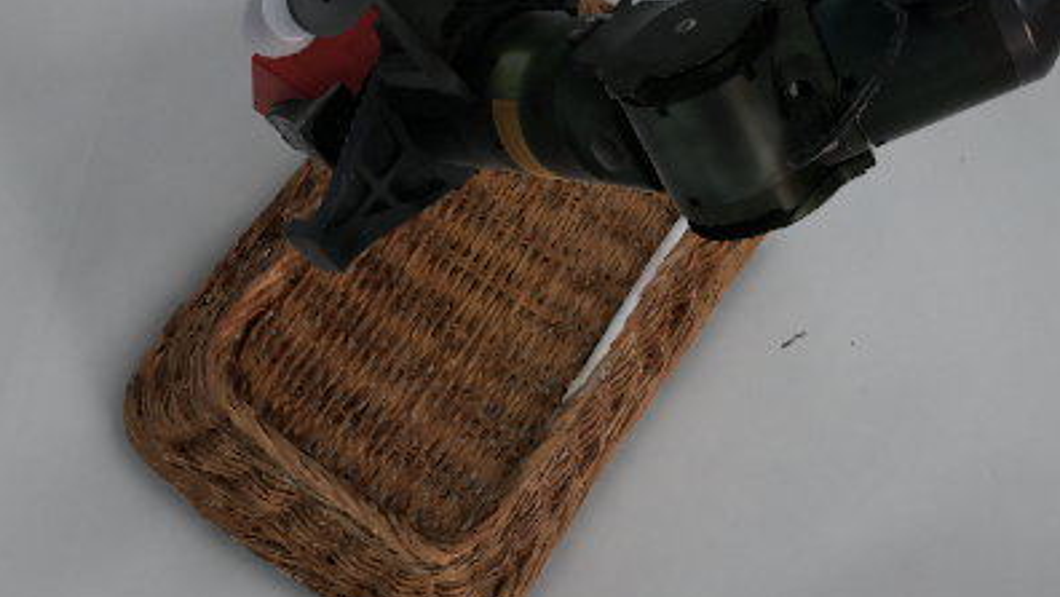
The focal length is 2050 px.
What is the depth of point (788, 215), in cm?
63.3
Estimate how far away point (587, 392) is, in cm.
84.0
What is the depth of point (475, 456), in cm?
83.9
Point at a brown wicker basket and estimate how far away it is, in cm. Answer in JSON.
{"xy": [252, 464], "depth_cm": 83.5}
